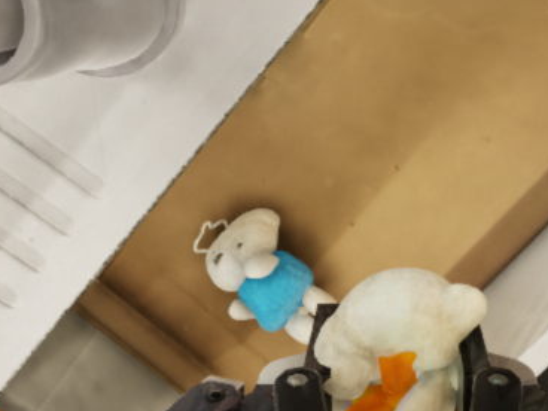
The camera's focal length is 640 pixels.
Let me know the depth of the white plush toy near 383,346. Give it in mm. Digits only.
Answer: 174
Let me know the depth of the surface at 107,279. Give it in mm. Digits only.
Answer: 367
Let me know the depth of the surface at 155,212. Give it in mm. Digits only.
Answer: 348
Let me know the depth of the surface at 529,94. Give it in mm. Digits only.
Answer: 280
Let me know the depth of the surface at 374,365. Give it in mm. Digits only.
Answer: 177
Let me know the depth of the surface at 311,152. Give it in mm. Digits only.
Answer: 316
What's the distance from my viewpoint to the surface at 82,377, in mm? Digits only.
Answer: 324
